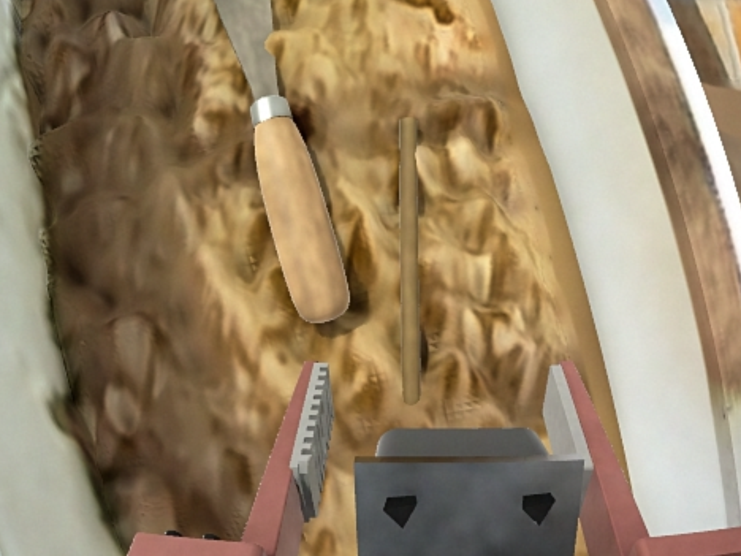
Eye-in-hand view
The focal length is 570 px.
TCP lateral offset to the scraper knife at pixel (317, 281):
Left by 1.6 inches.
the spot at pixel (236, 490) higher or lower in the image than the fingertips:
Lower.
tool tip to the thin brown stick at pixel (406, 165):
3.5 inches.
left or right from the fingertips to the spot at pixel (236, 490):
Left.
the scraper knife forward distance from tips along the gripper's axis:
1.6 inches.
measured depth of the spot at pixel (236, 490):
8.1 inches.
